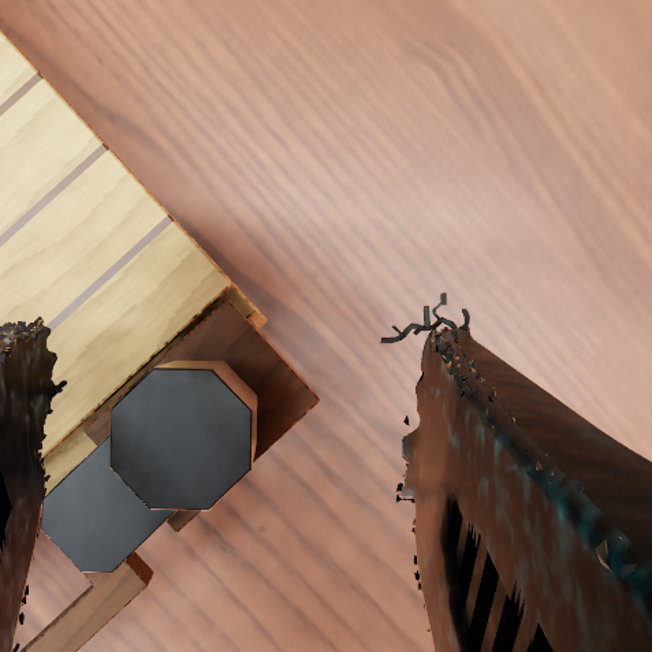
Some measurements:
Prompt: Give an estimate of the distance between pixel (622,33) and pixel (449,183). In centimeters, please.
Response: 7.7

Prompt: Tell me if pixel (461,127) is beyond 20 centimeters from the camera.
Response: Yes

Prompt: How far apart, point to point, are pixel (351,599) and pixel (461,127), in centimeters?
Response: 15.8

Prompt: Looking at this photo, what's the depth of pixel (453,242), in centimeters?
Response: 25.6

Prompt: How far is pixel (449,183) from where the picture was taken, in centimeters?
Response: 25.6

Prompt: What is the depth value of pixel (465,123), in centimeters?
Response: 25.7

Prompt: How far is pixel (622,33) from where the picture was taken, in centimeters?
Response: 26.0

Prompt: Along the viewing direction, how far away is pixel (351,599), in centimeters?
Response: 25.4

